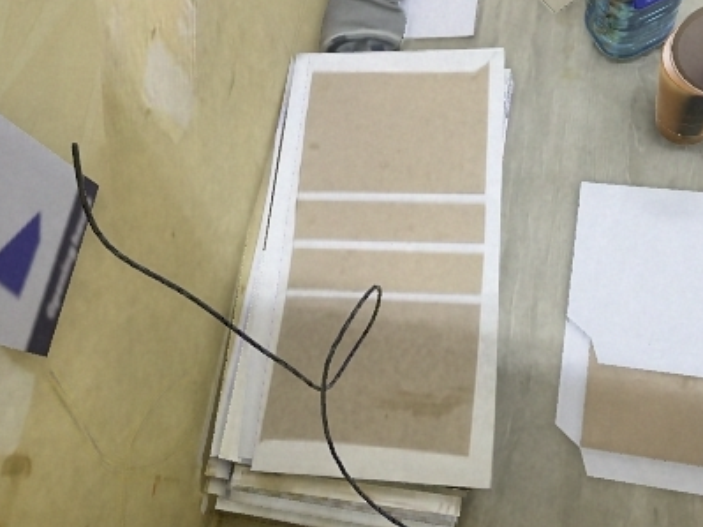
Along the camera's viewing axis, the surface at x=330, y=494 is 53 cm out.
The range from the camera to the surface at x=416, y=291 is 56 cm.
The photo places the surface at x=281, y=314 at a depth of 58 cm.
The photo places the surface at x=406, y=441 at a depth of 51 cm.
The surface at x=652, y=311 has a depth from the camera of 55 cm.
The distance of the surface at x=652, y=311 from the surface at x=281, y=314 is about 34 cm.
